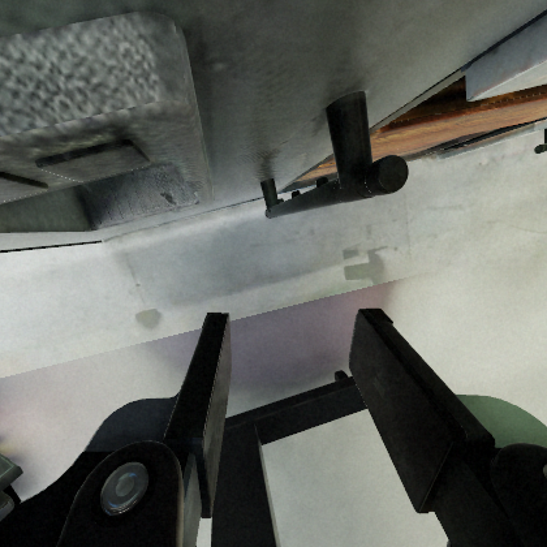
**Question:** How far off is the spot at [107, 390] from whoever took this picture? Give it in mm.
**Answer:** 491 millimeters

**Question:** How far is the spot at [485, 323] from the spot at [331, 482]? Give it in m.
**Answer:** 0.606 meters

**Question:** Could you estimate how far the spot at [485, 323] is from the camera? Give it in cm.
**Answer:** 68.8 centimeters

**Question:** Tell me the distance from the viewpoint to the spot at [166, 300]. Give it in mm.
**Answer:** 487 millimeters

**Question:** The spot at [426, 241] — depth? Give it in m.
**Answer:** 0.602 meters

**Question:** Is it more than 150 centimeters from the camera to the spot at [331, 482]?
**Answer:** no

